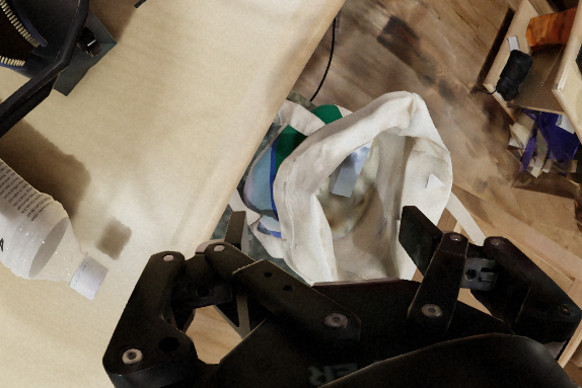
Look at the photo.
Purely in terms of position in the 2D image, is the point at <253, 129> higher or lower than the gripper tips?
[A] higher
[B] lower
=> A
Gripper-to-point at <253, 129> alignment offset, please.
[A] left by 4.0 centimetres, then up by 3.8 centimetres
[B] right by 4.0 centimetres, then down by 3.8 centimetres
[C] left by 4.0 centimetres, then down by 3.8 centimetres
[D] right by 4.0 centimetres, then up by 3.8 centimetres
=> A
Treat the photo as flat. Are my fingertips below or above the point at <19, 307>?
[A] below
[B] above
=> B
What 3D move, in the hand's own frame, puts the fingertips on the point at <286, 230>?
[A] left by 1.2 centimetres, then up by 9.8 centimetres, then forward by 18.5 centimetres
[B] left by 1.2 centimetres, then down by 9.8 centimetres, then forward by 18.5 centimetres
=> B
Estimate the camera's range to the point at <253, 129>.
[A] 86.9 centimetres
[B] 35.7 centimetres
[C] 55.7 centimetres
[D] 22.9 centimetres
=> D
